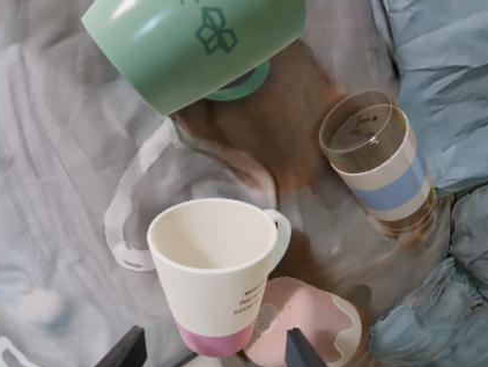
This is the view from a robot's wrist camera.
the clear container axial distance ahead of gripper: 2.3 cm
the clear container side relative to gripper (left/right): Right
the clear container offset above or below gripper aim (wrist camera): Up: 11.6 cm
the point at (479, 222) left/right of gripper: Right
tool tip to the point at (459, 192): 41.6 cm
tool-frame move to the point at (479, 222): Right: 39.5 cm, then up: 3.7 cm, then forward: 14.1 cm
